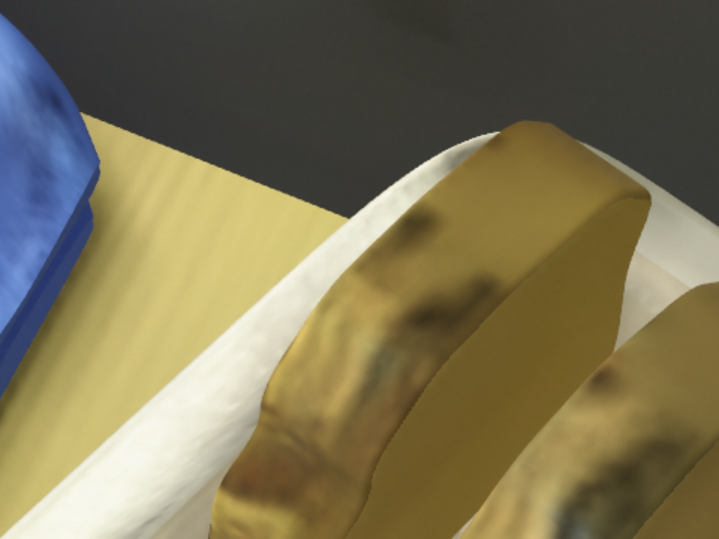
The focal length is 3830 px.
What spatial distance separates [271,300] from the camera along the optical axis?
70.5 centimetres

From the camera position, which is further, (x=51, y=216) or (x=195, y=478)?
(x=51, y=216)

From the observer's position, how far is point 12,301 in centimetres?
85.1

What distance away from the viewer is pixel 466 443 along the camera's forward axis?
681mm

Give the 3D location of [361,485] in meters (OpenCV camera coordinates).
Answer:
(0.000, 0.036, 0.645)

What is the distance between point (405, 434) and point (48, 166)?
0.25m

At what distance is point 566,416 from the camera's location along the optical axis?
0.63m

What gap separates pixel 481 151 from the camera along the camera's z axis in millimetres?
666

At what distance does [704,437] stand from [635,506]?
0.71 inches

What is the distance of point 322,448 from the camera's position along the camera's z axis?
0.65m

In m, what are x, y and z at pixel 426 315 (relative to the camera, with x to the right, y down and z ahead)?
(0.011, 0.008, 0.641)

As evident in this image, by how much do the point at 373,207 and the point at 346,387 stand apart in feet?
0.29

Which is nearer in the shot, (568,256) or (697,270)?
(568,256)

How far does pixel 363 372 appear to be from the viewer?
640 mm

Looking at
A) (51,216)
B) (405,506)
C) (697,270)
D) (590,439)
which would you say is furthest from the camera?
(51,216)

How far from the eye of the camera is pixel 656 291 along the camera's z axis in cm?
72.8

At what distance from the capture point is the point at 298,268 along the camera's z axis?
0.71 meters

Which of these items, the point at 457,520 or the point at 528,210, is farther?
the point at 457,520

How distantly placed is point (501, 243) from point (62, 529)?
0.302 ft

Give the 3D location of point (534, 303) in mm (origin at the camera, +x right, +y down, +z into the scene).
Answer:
(30, 6, 663)

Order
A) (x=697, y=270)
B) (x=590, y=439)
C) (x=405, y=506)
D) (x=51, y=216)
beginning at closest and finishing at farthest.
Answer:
(x=590, y=439), (x=405, y=506), (x=697, y=270), (x=51, y=216)

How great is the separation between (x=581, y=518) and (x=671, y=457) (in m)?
0.02

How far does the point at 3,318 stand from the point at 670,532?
9.46 inches
